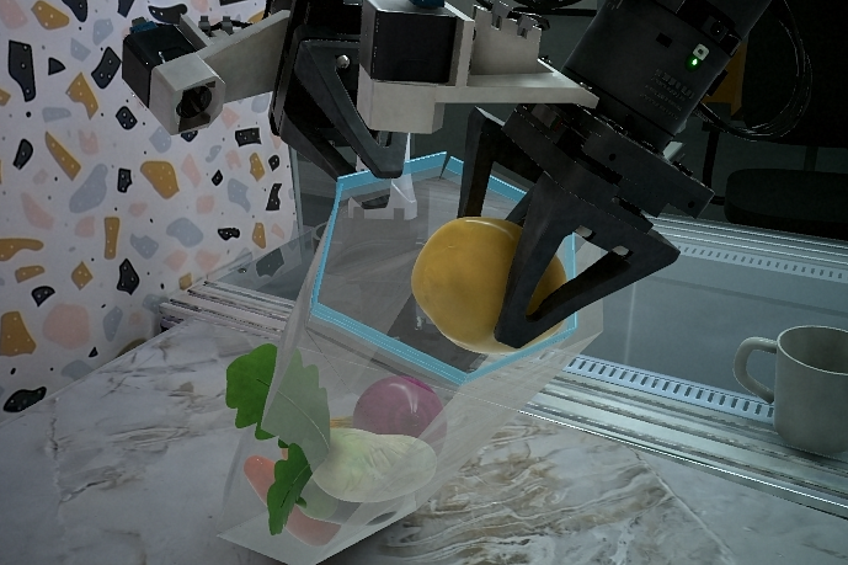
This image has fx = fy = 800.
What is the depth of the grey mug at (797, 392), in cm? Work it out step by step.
Physical size: about 10.8 cm
Opposite edges: (780, 436), (823, 326)
Size in pixels = sqrt((823 - 780)^2 + (436 - 326)^2) = 118 px
Distance = focal length * physical size / size in pixels = 800 * 10.8 / 118 = 73.2 cm
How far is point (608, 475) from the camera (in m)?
0.681
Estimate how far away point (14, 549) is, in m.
0.614
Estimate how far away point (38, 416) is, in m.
0.779
